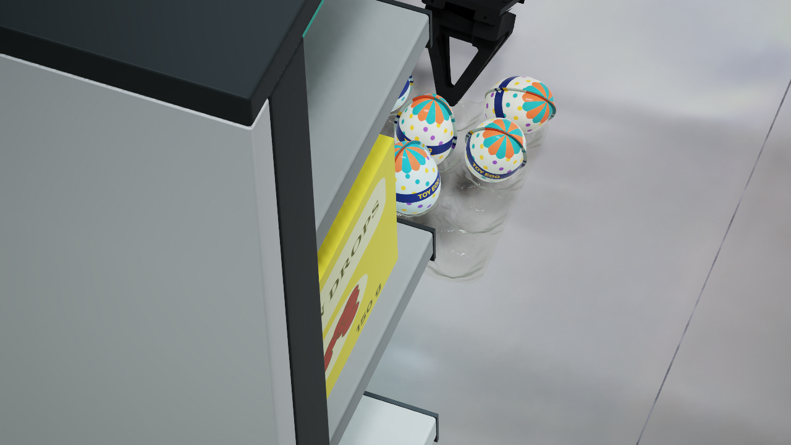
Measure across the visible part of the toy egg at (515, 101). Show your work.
True size ≈ 5.7 cm
Opposite edges: (488, 90), (553, 116)
Size in the image = sqrt((553 - 488)^2 + (116 - 90)^2) = 70 px
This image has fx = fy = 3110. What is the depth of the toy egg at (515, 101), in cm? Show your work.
Distance from the camera = focal length * true size / size in the image = 3110 * 5.7 / 70 = 253.2 cm
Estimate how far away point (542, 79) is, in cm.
268.8
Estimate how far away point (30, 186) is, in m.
1.477
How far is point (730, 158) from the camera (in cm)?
262.9
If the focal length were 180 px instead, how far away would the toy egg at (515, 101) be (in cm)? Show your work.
Distance from the camera = focal length * true size / size in the image = 180 * 5.7 / 70 = 14.7 cm
